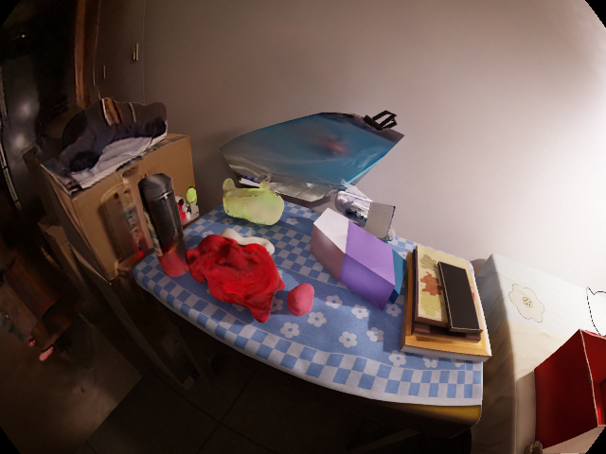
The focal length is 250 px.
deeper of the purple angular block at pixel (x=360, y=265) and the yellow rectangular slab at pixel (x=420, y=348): the purple angular block
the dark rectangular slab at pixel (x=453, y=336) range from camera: 33.1 cm
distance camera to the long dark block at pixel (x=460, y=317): 33.6 cm
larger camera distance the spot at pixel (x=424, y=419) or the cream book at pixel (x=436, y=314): the cream book at pixel (x=436, y=314)
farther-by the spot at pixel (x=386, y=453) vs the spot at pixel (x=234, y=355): 26.8 cm
